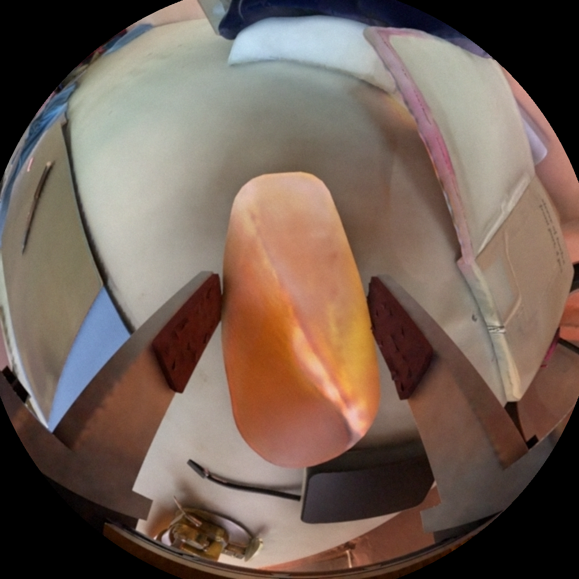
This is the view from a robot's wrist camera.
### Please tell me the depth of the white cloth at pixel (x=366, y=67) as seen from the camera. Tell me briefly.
Roughly 11 centimetres.

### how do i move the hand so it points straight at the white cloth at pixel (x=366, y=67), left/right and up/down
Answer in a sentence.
Go 6 centimetres to the right and 17 centimetres up.

